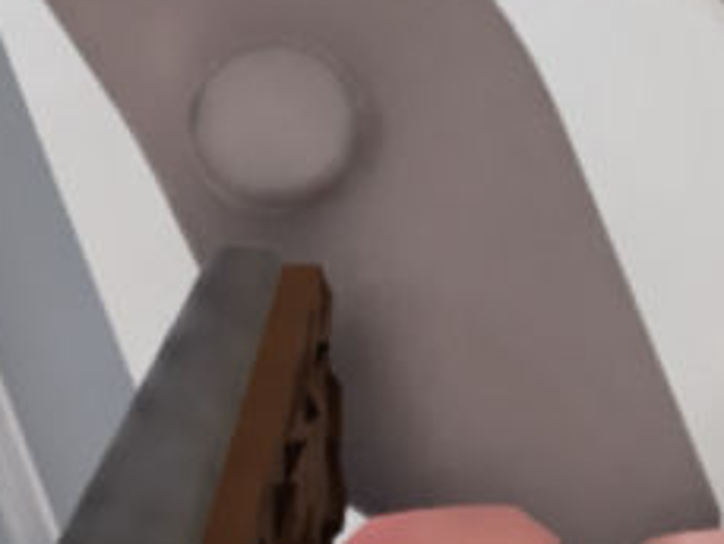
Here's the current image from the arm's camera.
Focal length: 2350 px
**distance from camera to point [390, 279]? Reply in plain English.**
Looks like 0.133 m.

**Tell me if point [447, 542] is nearer to the camera than 0.06 m. True or false?**
False

**If I'm looking through this camera, how far away is point [618, 447]? Reply in plain English.**
It's about 0.130 m away.

**Give me the depth of point [637, 362]. Reply in plain English.**
The depth is 0.131 m.

**Estimate the camera's range to point [573, 178]. Reply in plain English.**
0.133 m from the camera.

**how far is it point [140, 412] to point [573, 178]
Reply in plain English.**
That's roughly 0.038 m.

**Say how far point [339, 45] is from point [637, 362]. Reply in plain English.**
Approximately 0.025 m.

